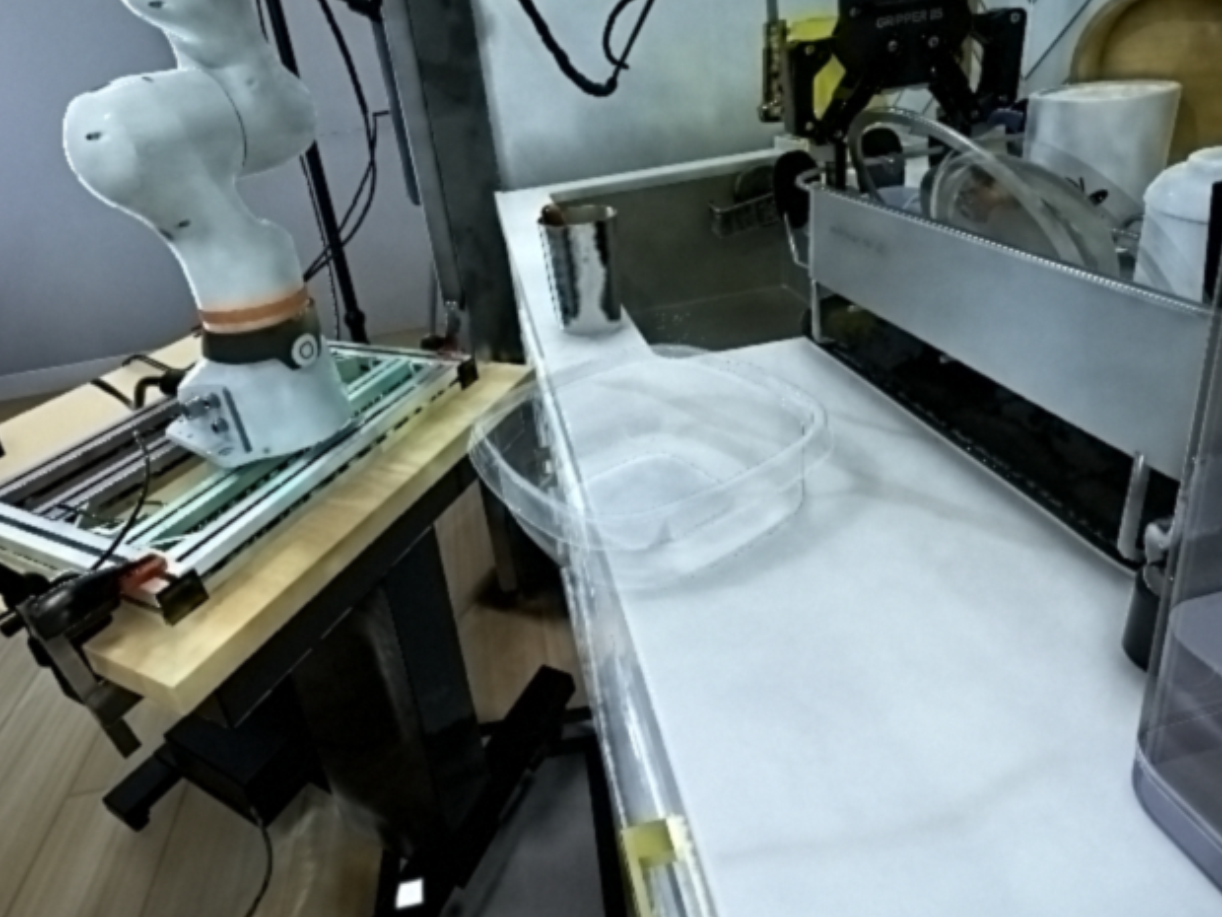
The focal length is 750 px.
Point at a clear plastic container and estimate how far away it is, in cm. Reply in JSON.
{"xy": [673, 426], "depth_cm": 47.8}
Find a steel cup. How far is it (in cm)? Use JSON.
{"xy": [594, 237], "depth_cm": 59.8}
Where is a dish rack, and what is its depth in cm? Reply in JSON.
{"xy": [1061, 391], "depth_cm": 30.7}
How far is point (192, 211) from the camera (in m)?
0.69
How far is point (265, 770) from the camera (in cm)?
117.9
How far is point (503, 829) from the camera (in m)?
1.21
